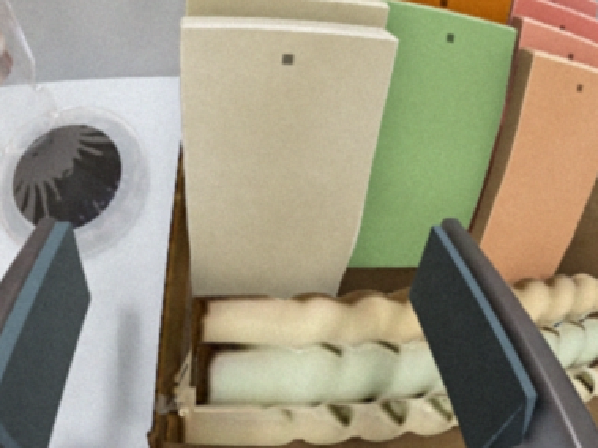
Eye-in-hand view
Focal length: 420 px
which is nearer, the peach slab near (559, 182) or the cream slab near (276, 185)
Answer: cream slab
Which is more close to camera, the green twisted candle near (283, 376) or the glass candle holder near (92, 194)?
Answer: green twisted candle
Give me the depth of the surface at (254, 384). I need it in inches. Number only.
Answer: 4.3
From where this photo was taken, how far away is the surface at (305, 352), in inches? Number only.
Answer: 4.7
Could you work out the distance between the cream slab near (276, 185) and the surface at (411, 261), in inches? Number only.
Answer: 2.7
Estimate depth: the surface at (406, 204). I need it in inches. Number only.
Answer: 5.5
From this vantage point, how far off is the surface at (581, 0), in inches? Number only.
Answer: 4.8
